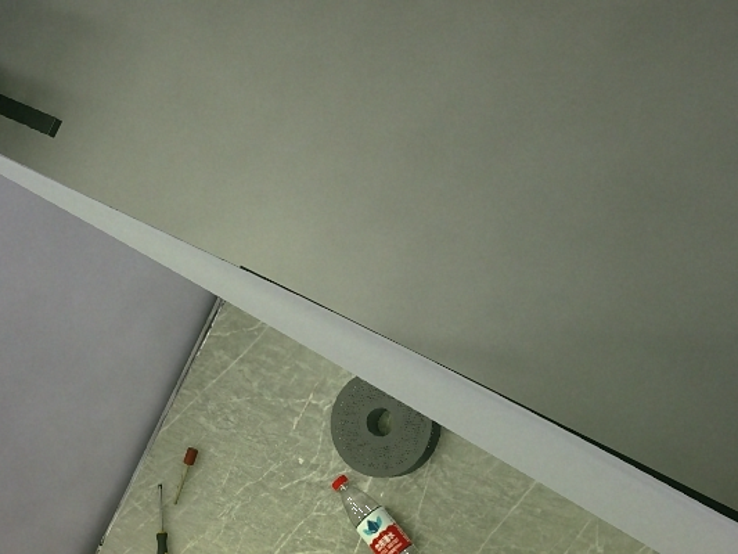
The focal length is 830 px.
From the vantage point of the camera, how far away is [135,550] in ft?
5.67

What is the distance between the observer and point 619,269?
7.368ft

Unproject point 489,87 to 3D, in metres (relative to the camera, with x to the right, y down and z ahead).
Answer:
(0.365, -0.572, 2.497)

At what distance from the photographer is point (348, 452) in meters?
1.54

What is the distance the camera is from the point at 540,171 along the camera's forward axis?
2.38m

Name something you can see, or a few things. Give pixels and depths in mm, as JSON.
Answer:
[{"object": "clear bottle", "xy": [366, 510], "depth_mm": 1514}]

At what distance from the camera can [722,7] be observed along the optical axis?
2303mm

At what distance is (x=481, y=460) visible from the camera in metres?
1.52

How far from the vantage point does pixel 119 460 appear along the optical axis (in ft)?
5.74

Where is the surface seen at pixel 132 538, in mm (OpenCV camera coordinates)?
(-494, 545, 1738)

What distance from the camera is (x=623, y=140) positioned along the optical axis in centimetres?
231.9

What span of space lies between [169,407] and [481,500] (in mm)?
704

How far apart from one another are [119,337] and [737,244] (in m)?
1.56

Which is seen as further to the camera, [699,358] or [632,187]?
[632,187]

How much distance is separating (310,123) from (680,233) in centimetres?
119.5

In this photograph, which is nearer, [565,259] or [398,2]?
[565,259]

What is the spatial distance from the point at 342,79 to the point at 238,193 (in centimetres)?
50.2

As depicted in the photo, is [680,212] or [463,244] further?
[463,244]
